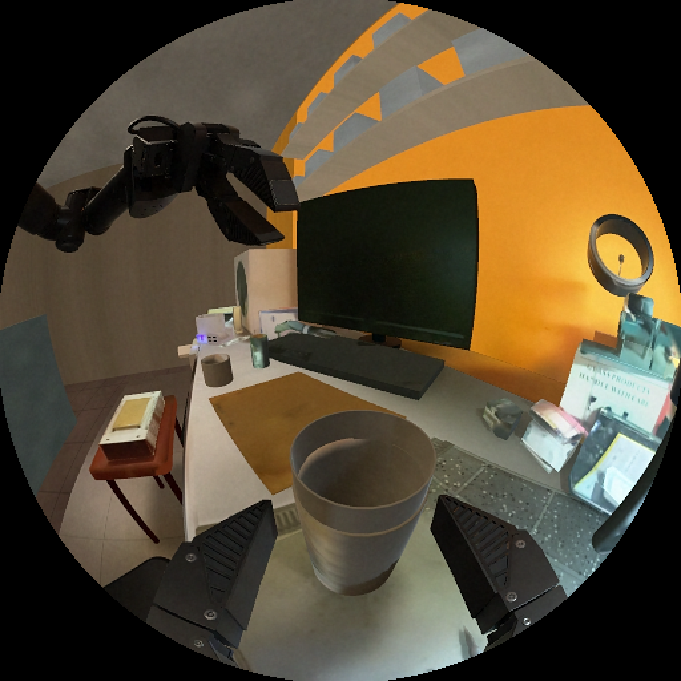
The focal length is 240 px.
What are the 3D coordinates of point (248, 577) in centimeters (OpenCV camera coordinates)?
(-3.5, 9.0, 5.2)

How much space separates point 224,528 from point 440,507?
0.338ft

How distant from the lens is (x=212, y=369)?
0.373m

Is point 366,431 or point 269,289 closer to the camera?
point 366,431

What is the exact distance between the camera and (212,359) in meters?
0.419

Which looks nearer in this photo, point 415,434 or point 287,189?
point 415,434

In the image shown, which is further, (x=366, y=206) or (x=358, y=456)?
(x=366, y=206)

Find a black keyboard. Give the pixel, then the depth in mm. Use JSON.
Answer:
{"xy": [382, 361], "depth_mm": 472}

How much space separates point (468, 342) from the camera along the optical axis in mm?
427

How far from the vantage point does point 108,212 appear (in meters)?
0.227

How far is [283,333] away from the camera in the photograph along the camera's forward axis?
26.48 inches

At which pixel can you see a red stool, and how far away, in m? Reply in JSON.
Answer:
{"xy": [125, 471], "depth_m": 0.400}

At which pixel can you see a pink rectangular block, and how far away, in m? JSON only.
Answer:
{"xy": [569, 434], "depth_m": 0.167}

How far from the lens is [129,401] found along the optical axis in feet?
2.054

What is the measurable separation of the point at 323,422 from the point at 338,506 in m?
0.048

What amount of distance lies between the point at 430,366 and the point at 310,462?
38.9 centimetres

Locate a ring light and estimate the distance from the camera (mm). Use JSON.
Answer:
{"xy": [592, 249], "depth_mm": 160}

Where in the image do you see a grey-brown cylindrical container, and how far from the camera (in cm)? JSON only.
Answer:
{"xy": [351, 512], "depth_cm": 5.7}

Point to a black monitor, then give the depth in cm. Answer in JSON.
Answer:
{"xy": [399, 233], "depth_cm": 44.7}

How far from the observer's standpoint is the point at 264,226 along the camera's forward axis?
0.180m

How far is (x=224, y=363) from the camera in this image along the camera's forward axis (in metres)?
0.386

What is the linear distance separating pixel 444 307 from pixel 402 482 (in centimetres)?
39.6

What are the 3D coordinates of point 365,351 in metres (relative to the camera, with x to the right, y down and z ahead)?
(0.055, 0.025, 0.526)
